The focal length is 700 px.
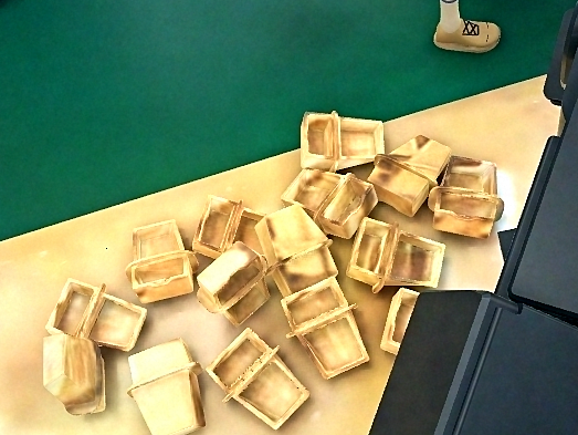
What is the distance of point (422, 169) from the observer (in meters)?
0.72

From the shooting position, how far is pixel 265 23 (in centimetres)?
90.3

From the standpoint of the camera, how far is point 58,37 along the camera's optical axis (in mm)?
933

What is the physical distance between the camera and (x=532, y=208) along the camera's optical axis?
1.336ft

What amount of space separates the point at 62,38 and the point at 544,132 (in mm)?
608

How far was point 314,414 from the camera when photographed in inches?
25.41

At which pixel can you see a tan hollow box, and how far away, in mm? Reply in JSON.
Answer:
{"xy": [355, 142], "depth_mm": 783}

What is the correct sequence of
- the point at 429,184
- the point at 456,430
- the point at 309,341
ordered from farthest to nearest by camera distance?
the point at 429,184 > the point at 309,341 > the point at 456,430

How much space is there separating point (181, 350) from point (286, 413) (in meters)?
0.12

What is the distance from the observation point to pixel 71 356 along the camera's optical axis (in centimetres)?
61.8

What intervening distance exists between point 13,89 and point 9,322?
327mm

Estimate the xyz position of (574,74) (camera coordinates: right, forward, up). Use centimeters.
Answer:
(16.7, 42.6, 8.2)

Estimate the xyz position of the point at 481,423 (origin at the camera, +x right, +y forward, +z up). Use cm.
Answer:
(9.8, 35.2, -10.5)

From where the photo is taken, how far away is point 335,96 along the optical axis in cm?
83.6

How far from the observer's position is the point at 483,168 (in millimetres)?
740

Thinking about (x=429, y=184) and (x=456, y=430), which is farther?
(x=429, y=184)

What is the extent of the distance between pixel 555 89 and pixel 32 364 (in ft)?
1.79
